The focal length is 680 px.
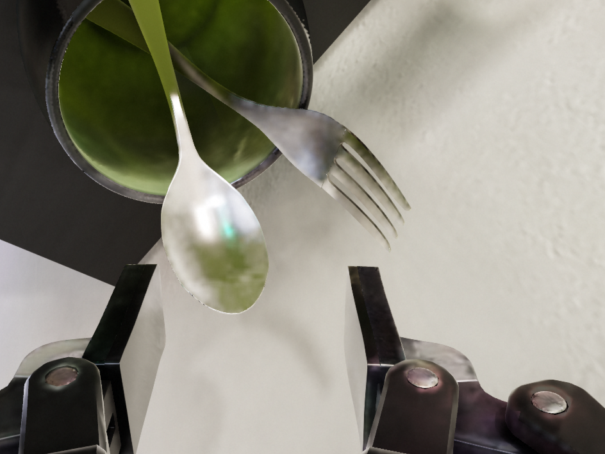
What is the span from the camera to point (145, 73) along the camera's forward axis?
0.31 m

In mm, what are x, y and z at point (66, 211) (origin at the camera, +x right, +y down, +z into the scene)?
(-127, -8, 365)

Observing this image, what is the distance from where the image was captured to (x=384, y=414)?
10.0 centimetres

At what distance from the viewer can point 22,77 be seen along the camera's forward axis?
1.030 feet

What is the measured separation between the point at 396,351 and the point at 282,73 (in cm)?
17.6

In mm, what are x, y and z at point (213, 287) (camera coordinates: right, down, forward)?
(-30, 20, 226)

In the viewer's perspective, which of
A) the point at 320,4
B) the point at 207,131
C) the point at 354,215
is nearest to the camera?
the point at 354,215

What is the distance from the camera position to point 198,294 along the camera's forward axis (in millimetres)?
220

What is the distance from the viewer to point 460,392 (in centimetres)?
11.4

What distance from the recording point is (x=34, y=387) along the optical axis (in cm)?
10.4

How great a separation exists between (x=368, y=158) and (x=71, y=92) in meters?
0.13

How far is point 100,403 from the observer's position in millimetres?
102

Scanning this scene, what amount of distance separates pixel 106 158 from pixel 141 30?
5.1 centimetres

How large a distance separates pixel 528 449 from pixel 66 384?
71 mm

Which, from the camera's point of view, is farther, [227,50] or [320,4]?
[320,4]

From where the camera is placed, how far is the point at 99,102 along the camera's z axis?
29.2 centimetres

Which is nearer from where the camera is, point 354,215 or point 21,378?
point 21,378
